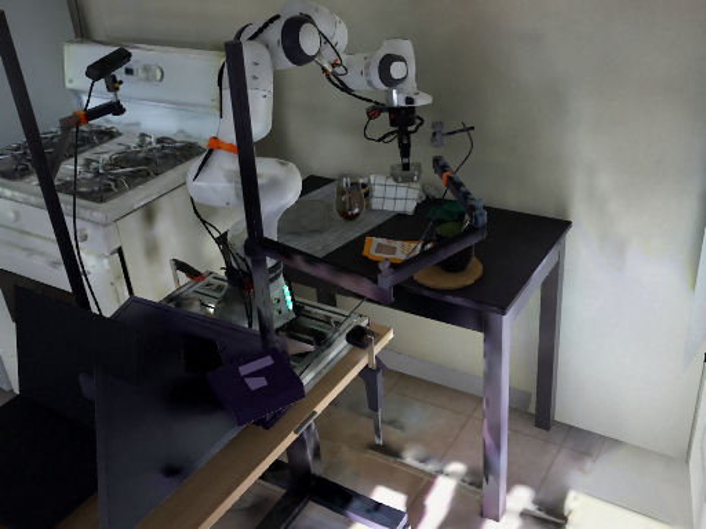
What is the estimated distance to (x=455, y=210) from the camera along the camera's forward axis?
89.27 inches

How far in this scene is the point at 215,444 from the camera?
50.62 inches

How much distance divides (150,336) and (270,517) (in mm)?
789

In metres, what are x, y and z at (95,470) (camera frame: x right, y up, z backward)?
(-0.484, -0.388, -1.441)

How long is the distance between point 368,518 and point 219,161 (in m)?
1.071

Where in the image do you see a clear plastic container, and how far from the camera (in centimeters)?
(396, 175), 209.3 centimeters

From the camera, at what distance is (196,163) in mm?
1658

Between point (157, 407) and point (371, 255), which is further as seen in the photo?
point (371, 255)

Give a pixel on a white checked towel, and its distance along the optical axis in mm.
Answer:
(384, 196), 2321 mm

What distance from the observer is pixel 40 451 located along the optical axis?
1.499 metres

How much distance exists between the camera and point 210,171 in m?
1.631

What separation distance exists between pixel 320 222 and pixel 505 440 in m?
0.807

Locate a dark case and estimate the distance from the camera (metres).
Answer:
(273, 380), 1.365 metres

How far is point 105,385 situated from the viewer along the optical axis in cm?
145.8

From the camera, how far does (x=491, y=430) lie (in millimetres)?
2035

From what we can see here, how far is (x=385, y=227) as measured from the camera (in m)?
2.223

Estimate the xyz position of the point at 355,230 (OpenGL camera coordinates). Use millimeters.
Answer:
(6, 98, -2220)

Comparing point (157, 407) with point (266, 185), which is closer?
point (157, 407)

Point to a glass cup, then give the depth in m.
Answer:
(349, 207), 2.212 m

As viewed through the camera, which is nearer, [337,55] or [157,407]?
[157,407]

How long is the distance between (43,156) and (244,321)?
54.4cm
